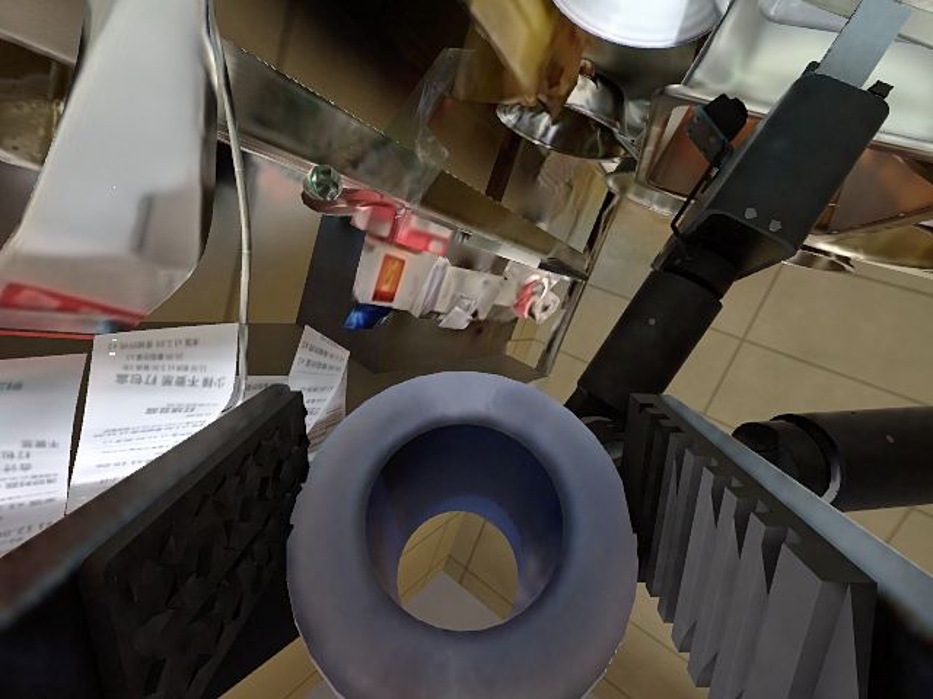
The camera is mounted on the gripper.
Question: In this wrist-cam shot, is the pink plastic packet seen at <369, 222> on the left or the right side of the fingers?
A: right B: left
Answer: B

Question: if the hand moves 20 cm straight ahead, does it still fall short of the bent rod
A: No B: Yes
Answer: A

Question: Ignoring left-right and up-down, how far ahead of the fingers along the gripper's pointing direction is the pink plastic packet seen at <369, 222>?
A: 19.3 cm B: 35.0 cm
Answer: B

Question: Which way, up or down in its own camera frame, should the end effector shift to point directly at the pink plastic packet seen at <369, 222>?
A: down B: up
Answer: B

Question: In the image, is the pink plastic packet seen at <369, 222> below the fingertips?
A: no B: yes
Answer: A

